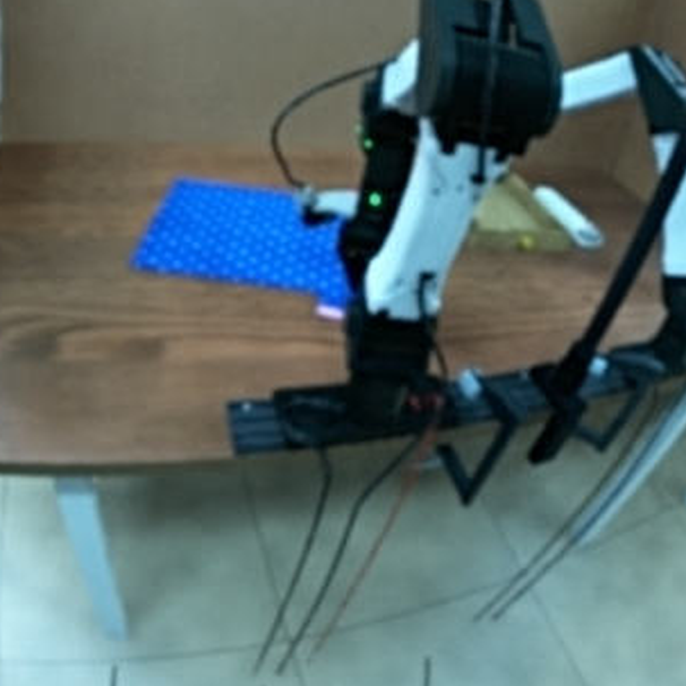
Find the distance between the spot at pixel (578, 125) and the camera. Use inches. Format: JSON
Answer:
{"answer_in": 55.0}
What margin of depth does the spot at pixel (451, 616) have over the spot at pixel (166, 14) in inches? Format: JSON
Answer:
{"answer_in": 12.0}
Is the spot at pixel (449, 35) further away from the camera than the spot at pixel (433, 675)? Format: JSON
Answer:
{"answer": false}
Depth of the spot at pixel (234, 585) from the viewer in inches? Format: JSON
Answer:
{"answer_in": 46.7}
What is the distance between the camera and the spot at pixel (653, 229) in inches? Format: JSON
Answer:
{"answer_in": 20.5}
